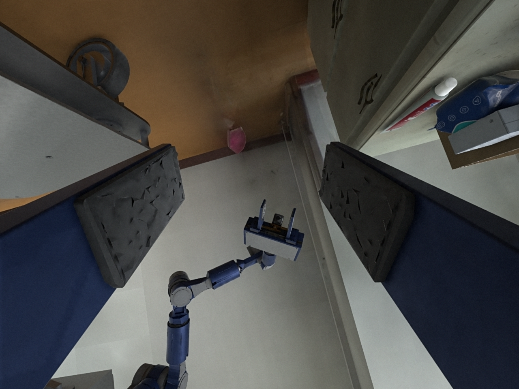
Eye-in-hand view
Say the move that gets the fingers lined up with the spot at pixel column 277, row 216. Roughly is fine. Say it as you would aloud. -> right six centimetres / down twenty-five centimetres
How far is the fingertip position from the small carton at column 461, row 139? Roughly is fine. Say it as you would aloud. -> forty-one centimetres
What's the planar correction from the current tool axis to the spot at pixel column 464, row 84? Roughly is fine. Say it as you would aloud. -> right thirty centimetres / up five centimetres
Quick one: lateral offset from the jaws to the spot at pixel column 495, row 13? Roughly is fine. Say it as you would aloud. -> right twenty-one centimetres
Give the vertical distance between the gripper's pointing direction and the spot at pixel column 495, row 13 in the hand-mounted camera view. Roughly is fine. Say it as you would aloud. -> up ten centimetres
